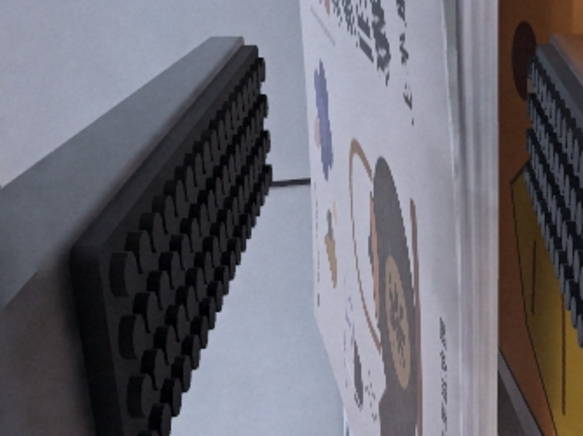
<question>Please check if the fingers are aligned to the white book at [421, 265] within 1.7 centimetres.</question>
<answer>Nope</answer>
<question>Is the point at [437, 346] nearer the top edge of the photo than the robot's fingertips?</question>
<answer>Nope.</answer>
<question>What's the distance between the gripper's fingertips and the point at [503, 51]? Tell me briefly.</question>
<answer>The point at [503, 51] is 3.8 centimetres away.</answer>
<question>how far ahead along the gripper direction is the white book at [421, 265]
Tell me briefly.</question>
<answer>Estimated 2.7 centimetres.</answer>
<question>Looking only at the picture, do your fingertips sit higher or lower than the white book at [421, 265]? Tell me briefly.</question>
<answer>In the picture, the fingertips appear higher than the white book at [421, 265].</answer>
